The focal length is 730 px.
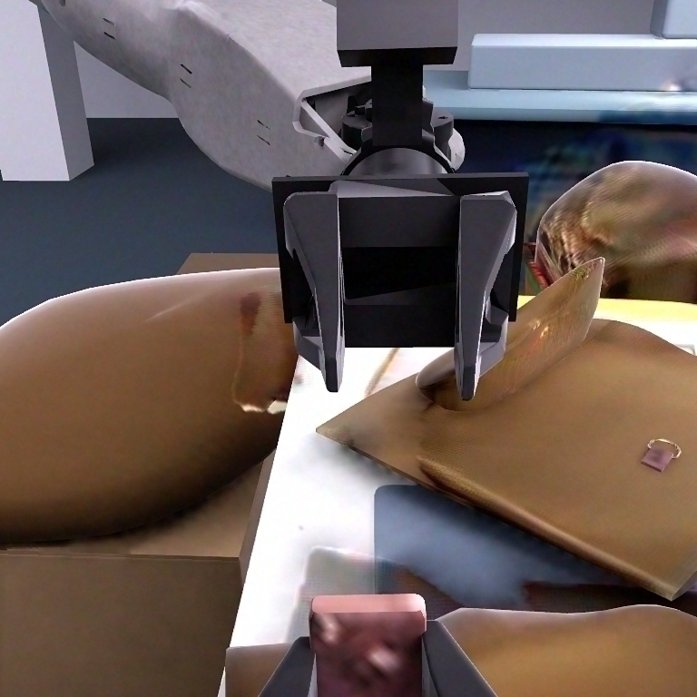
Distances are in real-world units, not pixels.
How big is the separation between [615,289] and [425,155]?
1498mm

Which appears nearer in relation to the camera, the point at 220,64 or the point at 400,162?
the point at 400,162

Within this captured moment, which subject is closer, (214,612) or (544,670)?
(544,670)

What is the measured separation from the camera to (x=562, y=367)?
69.4 centimetres

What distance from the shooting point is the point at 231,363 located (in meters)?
1.05

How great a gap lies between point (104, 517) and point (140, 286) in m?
0.57

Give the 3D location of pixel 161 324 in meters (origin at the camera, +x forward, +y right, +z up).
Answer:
(1.130, -0.291, 0.037)

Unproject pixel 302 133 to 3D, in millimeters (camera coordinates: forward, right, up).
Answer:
(388, -25, 115)

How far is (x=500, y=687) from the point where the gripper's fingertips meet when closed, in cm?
10.9

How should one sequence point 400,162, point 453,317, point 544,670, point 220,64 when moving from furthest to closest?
point 220,64
point 400,162
point 453,317
point 544,670

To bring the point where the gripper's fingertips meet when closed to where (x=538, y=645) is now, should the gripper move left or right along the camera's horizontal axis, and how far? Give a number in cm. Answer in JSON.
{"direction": "right", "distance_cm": 5.4}

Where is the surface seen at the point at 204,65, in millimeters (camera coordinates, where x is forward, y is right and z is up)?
(425, -84, 166)

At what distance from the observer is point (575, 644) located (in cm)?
22.6

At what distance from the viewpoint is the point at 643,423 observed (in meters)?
0.60

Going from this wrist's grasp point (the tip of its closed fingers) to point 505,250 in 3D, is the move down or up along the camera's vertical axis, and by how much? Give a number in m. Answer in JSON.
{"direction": "up", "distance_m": 0.082}

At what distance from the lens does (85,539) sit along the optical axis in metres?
0.94

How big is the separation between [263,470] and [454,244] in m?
0.86

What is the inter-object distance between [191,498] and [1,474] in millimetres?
233

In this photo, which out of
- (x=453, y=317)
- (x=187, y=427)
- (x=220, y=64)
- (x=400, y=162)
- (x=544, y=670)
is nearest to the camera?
(x=544, y=670)

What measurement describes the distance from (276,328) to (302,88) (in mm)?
787

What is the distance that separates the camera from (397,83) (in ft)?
0.93

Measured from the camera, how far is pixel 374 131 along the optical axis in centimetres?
29.3

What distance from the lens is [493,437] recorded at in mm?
570

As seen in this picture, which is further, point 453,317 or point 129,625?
point 129,625

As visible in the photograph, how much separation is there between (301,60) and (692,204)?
168.5 cm

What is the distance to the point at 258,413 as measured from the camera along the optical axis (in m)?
1.01

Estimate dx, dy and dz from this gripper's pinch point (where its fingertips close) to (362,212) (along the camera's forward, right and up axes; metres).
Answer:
(0.166, 0.002, 0.098)
